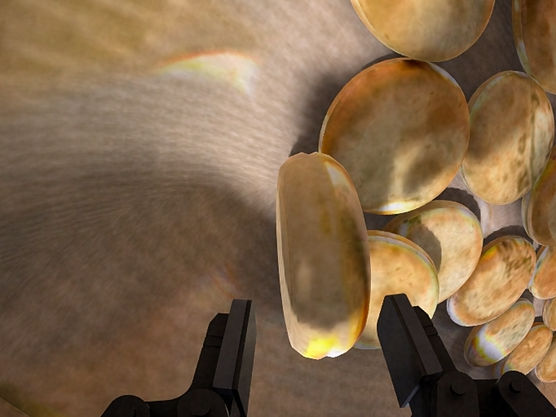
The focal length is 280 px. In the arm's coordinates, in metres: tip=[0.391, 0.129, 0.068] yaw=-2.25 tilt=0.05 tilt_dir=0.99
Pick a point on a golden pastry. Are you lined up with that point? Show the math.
Golden pastry: pixel (310, 201)
Where the gripper would land: (312, 213)
Error right in the image ~ -0.005 m
Error up in the image ~ 0.042 m
Image right, in the arm's axes = (cos(yaw), sin(yaw)) = (cos(-2.25), sin(-2.25)) = (-0.628, -0.778)
Image up, in the arm's axes = (-sin(yaw), cos(yaw)) = (0.778, -0.628)
Move = error right * image right + error up * image up = -0.005 * (-0.628, -0.778) + 0.042 * (0.778, -0.628) = (0.036, -0.022) m
Goal = tip + move = (0.391, 0.129) + (0.036, -0.022) = (0.427, 0.107) m
Length of the move = sqrt(0.036**2 + (-0.022)**2) = 0.042 m
Lined up (within 0.02 m)? 0.042 >= 0.02, so no
